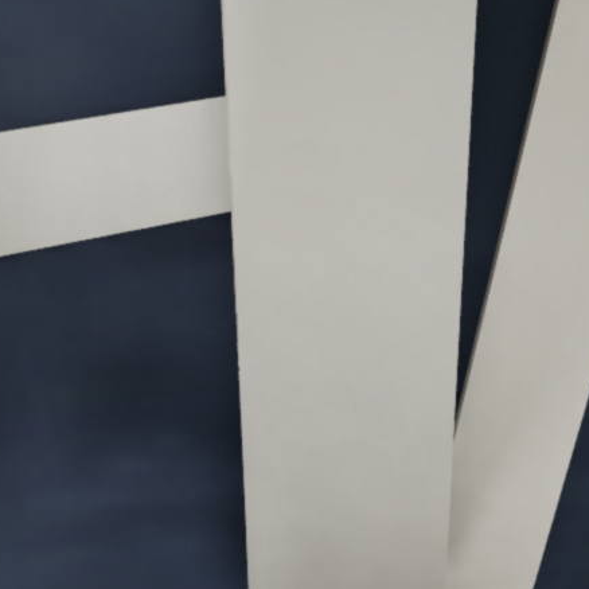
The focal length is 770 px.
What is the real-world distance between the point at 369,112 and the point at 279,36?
0.040 ft

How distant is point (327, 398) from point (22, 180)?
5.3 centimetres

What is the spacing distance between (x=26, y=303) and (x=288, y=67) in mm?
56

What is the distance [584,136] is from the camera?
12.8cm

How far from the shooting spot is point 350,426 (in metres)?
0.09

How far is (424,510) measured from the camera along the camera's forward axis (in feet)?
0.32

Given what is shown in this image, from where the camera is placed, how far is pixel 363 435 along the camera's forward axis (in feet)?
0.31

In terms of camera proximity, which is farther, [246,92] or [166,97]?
[166,97]

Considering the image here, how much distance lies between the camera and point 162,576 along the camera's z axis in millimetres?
134

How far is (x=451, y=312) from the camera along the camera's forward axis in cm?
9.0

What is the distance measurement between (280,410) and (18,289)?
0.152 feet

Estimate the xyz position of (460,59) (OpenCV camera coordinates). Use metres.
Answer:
(0.018, -0.025, 0.083)

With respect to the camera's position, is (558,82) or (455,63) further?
(558,82)

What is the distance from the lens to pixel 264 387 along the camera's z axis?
94 mm

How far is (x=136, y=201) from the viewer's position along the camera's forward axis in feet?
0.38

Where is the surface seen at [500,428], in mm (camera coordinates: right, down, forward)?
(38, 25, 140)

